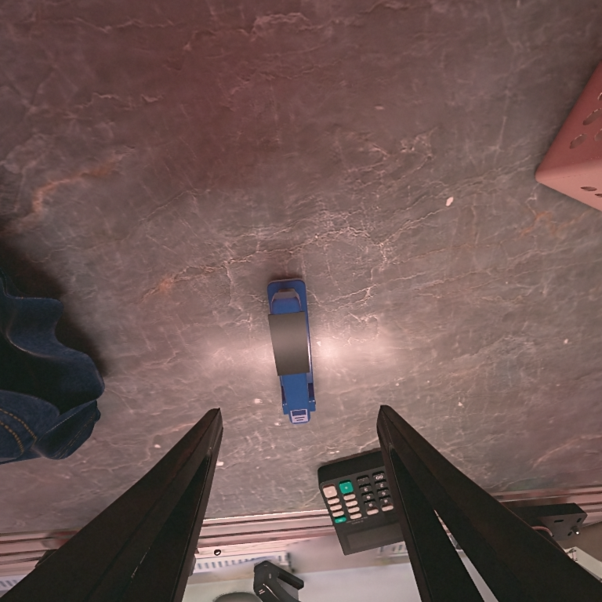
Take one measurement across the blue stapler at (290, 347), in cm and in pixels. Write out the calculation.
True span ≈ 14.8 cm
Edges: (285, 279), (297, 424)
Apparent span = √((297 − 285)² + (424 − 279)²) = 145 px
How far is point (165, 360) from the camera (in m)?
0.22
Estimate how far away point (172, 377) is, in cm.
22.5
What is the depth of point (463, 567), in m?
0.06
